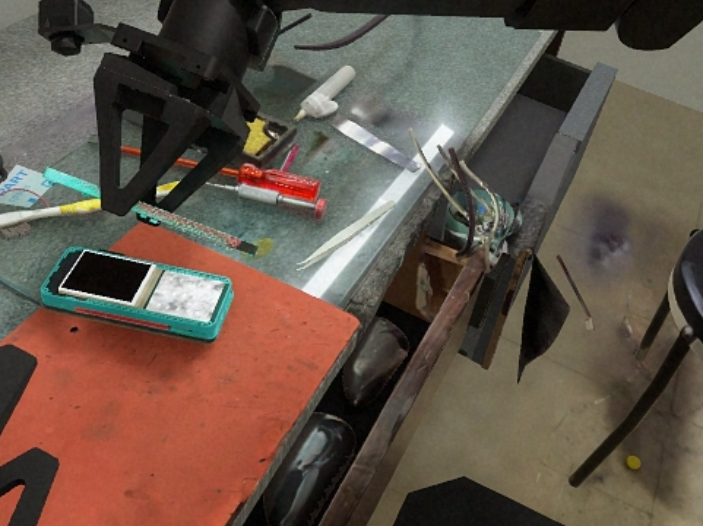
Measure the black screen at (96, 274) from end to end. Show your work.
Physical size ≈ 5.3 cm
Endpoints: (71, 269), (144, 285)
Size in the image = √((144 − 71)² + (285 − 269)²) = 75 px
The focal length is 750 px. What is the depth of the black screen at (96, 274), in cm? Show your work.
Depth = focal length × physical size / size in the image = 750 × 5.3 / 75 = 53.0 cm
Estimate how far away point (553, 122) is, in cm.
115.7
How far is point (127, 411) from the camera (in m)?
0.49
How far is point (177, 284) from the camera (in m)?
0.55
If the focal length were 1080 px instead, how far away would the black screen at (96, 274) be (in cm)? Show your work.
Depth = focal length × physical size / size in the image = 1080 × 5.3 / 75 = 76.3 cm
